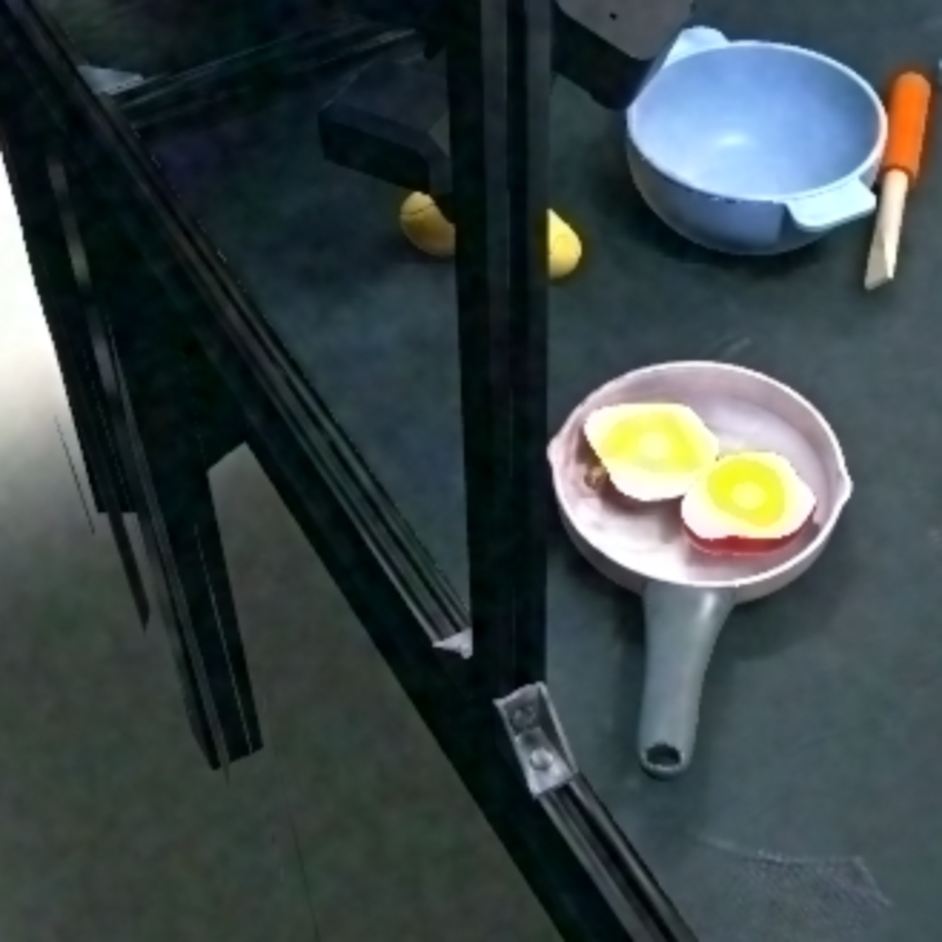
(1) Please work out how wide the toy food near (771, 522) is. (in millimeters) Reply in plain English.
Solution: The toy food near (771, 522): about 54 millimetres.
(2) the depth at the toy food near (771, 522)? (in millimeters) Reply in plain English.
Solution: It's 721 millimetres away.
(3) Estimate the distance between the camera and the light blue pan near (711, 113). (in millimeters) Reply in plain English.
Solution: The depth is 903 millimetres.
